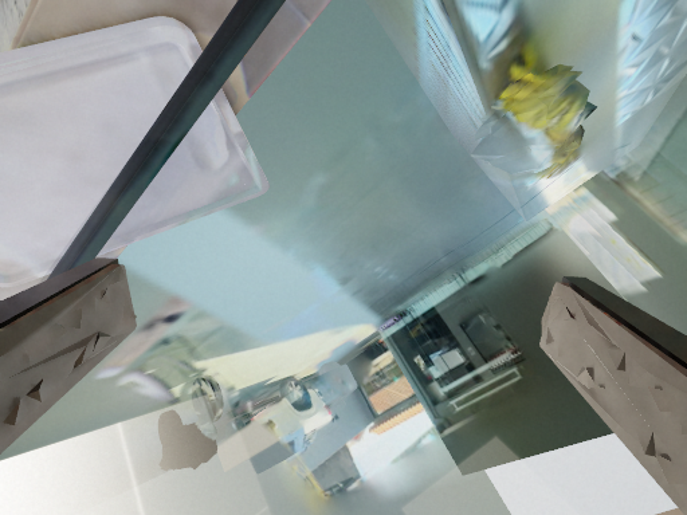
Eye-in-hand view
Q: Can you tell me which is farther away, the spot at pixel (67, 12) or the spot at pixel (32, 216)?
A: My answer is the spot at pixel (32, 216).
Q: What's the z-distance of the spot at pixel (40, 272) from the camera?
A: 56.0 cm from the camera.
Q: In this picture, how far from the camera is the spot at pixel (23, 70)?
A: Its depth is about 33.3 cm.
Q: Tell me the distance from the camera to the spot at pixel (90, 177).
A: Depth: 47.6 cm.
